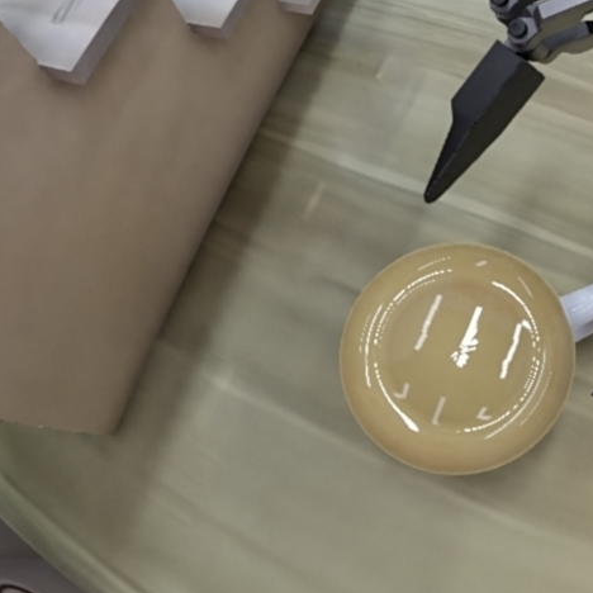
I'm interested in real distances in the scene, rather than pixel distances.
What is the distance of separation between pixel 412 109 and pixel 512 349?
0.19m

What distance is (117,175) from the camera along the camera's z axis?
25.4 centimetres

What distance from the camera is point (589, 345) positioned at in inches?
10.65

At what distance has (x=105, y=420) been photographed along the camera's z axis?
1.027 ft

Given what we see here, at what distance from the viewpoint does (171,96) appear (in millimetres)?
267

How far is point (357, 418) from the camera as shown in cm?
20.0

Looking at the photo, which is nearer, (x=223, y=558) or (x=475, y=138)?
(x=475, y=138)

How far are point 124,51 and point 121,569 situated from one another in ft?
0.89

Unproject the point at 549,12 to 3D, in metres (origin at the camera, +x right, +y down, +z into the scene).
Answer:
(0.074, -0.081, 0.145)

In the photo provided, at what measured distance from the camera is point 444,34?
1.110ft

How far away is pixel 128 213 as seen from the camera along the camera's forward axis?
0.27m

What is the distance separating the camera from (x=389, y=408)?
7.50 inches

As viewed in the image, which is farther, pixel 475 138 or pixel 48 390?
pixel 48 390

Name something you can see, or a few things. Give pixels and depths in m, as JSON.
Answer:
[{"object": "tan mug", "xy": [421, 337], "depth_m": 0.196}]

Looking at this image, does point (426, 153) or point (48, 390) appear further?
point (426, 153)

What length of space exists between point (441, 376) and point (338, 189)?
6.52 inches

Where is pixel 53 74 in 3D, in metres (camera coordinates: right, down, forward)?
(-0.090, -0.077, 0.191)

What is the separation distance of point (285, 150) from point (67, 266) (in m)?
0.16
